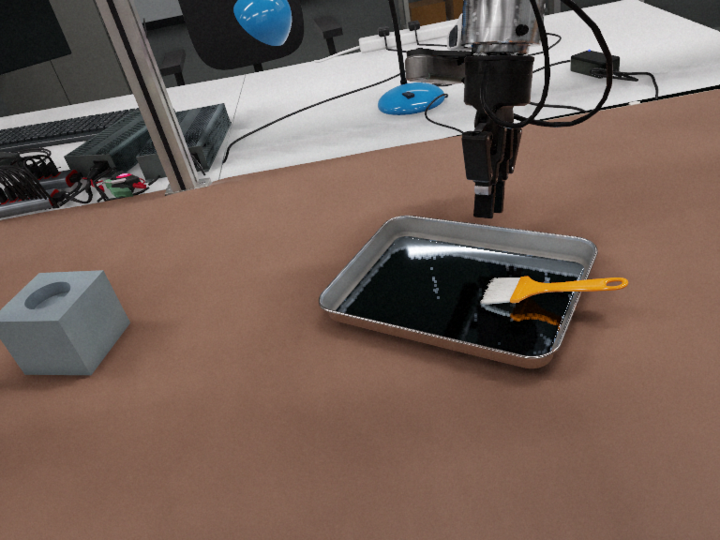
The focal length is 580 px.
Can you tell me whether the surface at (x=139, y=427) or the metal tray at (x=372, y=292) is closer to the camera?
The surface at (x=139, y=427)

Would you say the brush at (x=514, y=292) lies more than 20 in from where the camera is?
Yes

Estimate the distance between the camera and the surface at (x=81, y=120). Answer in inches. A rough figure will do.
Roughly 57 in

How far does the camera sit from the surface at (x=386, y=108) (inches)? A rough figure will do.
Roughly 46 in

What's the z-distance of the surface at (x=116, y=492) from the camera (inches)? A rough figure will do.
Roughly 20 in

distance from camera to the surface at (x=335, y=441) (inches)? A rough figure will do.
Roughly 20 in

